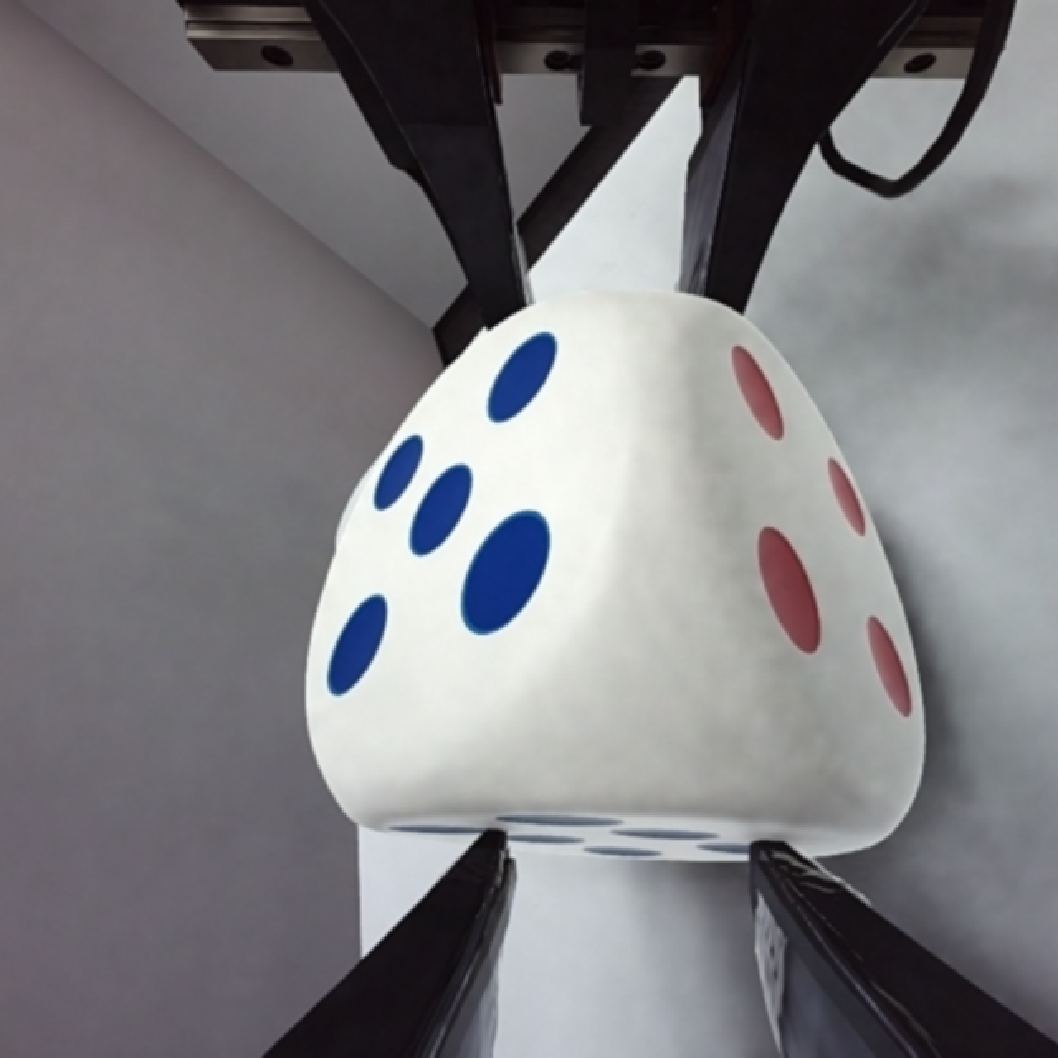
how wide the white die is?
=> Best guess: 3.9 inches.
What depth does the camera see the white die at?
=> 2.1 inches.
